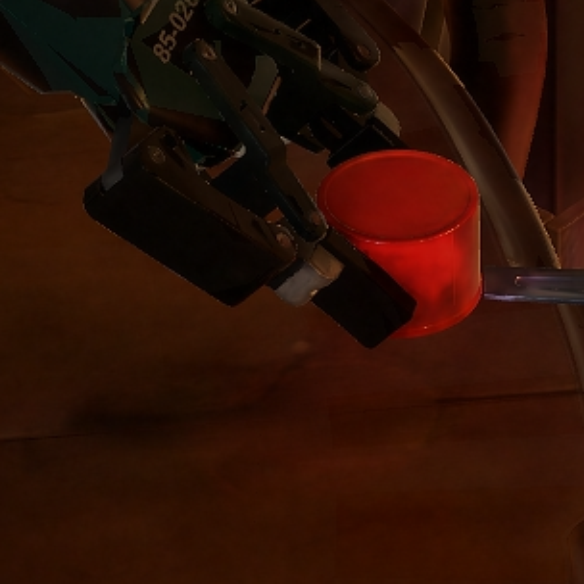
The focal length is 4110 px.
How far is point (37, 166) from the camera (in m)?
1.401
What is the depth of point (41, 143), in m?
1.412
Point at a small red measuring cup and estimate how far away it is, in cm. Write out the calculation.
Position in the image: (410, 225)
Opposite edges: (371, 151), (464, 318)
Apparent size = sqrt((464 - 371)^2 + (318 - 151)^2) = 191 px
True size ≈ 5.9 cm
Depth = focal length * true size / apparent size = 4110 * 5.9 / 191 = 127.0 cm
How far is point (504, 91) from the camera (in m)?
1.649
